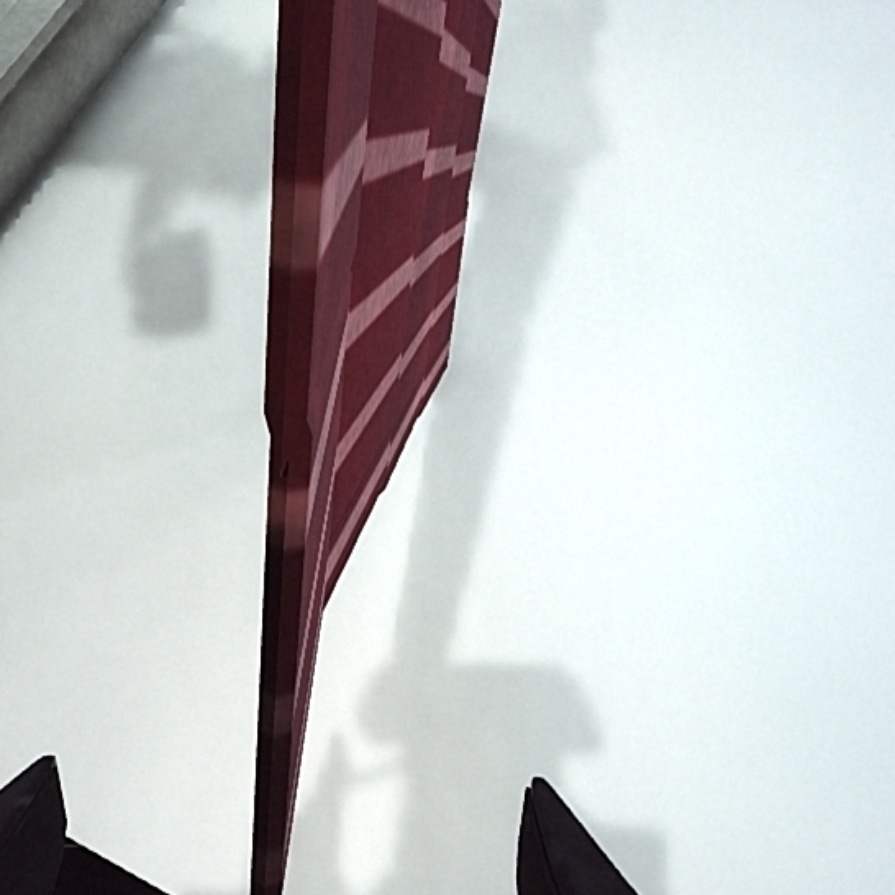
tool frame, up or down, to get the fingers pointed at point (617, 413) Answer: down
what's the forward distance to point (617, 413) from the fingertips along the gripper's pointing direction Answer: about 26.0 cm
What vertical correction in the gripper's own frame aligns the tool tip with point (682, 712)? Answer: down by 12.5 cm
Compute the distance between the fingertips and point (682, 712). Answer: about 24.8 cm
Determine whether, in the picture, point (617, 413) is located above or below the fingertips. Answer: above
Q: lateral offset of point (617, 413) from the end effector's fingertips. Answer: right by 11.5 cm
